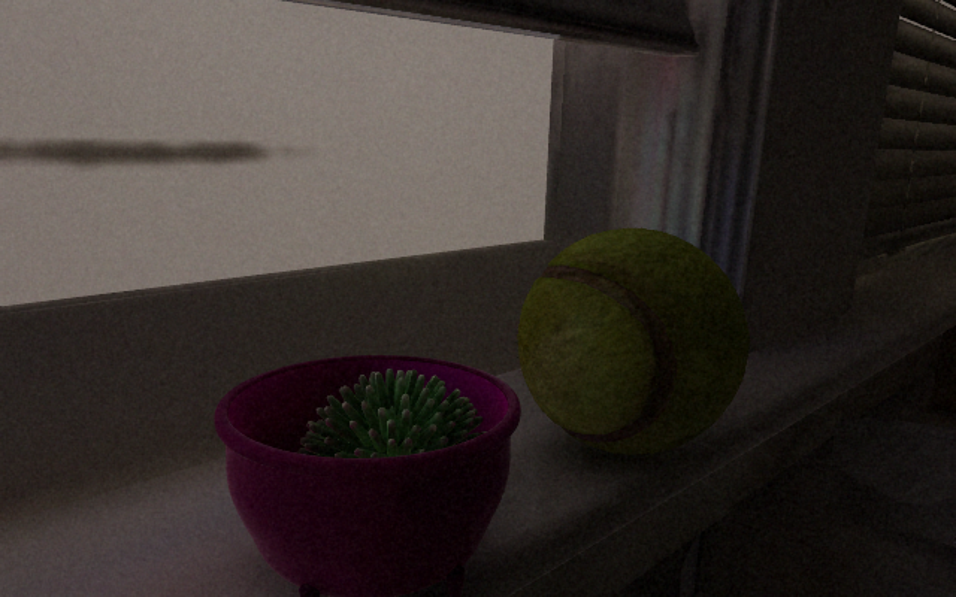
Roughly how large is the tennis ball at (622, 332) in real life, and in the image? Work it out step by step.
True span ≈ 5.9 cm
Edges: (543, 271), (724, 410)
Span in pixels = √((724 - 543)² + (410 - 271)²) = 228 px
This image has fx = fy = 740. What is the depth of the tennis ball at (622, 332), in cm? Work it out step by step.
Depth = focal length · true span / span in pixels = 740 · 5.9 / 228 = 19.1 cm
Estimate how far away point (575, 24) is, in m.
0.211
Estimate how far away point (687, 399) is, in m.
0.181
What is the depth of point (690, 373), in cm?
17.9
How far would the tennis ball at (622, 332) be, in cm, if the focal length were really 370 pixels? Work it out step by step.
Depth = focal length · true span / span in pixels = 370 · 5.9 / 228 = 9.6 cm
